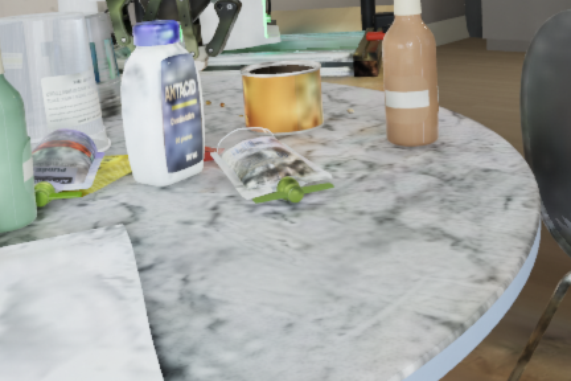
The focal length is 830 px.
gripper aperture needed for the white bottle seen at 167,76?
about 7.1 centimetres
The sauce bottle seen at 407,101 is how far from the camera?
about 75.4 centimetres
Which is the far one, the white rectangular slab or the green bottle seen at 1,209?
the green bottle
